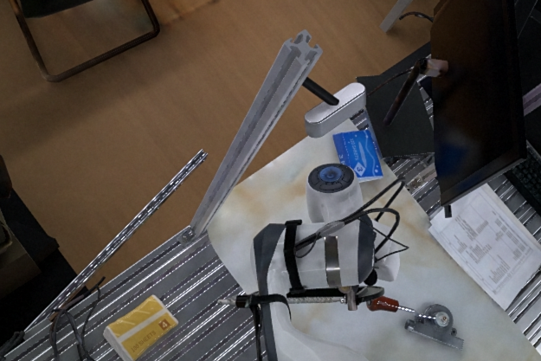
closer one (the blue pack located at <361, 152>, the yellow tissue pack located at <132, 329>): yellow tissue pack
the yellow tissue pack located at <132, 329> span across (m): 0.08
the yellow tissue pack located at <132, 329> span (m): 0.13
